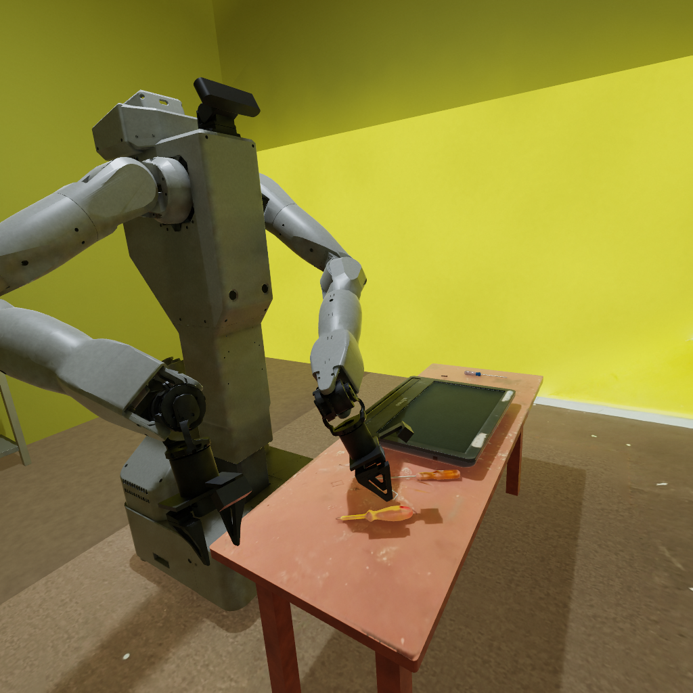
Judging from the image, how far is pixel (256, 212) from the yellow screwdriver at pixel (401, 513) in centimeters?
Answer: 82.7
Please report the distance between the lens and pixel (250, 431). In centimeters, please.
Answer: 124.7
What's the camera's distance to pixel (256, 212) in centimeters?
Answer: 110.4
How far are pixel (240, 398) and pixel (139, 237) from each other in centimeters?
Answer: 53.2
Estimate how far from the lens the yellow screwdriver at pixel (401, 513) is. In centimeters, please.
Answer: 81.1
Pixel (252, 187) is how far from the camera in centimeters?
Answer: 108.6
